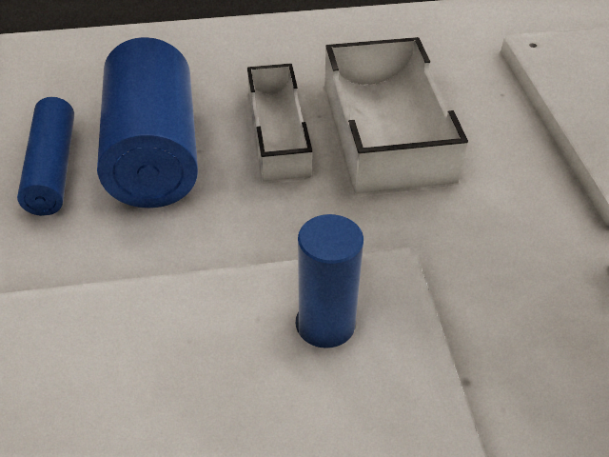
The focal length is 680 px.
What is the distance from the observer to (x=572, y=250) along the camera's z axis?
0.228 m

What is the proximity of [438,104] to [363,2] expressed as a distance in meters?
0.117

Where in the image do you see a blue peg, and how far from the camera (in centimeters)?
(328, 269), 16.3 centimeters

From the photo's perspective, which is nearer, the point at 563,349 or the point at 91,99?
the point at 563,349

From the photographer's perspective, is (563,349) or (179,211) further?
(179,211)

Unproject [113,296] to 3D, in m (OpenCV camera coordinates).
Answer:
(-0.055, 0.020, 0.198)

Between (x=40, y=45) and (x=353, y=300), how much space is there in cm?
21.5

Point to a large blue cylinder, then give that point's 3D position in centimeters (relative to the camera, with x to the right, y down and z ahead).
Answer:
[149,167], at (-5.1, -2.0, 22.7)

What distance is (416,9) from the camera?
332 millimetres

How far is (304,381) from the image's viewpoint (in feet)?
0.589

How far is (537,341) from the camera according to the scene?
0.204 metres

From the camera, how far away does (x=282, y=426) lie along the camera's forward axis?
0.561ft

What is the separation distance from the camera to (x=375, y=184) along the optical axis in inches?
9.59

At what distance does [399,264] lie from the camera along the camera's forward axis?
0.677ft

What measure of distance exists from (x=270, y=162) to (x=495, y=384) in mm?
107

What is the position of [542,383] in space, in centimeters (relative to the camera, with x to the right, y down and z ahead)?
(6.8, 4.4, 19.5)

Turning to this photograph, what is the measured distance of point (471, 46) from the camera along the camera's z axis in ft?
1.021

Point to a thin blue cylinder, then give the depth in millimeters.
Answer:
(44, 136), 245 millimeters

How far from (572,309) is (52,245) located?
6.68 inches

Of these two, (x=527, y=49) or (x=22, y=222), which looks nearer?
(x=22, y=222)
